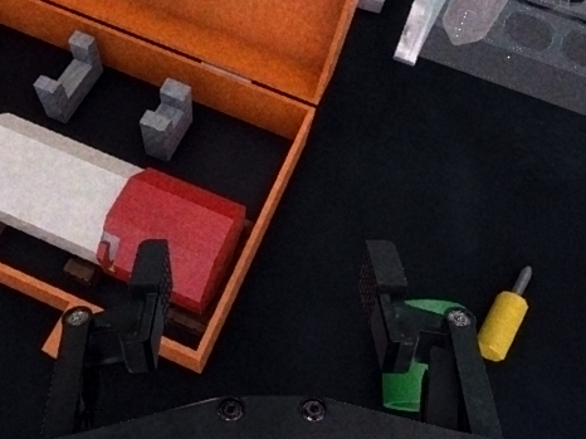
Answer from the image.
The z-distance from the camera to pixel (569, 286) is 305 mm.
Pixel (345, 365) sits 268 mm from the camera.
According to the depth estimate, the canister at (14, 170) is 225 mm from the camera.
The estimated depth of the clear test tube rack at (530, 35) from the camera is 363 mm.
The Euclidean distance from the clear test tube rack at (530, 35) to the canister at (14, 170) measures 327 mm.
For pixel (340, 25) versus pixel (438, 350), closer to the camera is pixel (438, 350).
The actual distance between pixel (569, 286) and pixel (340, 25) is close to 189 mm.
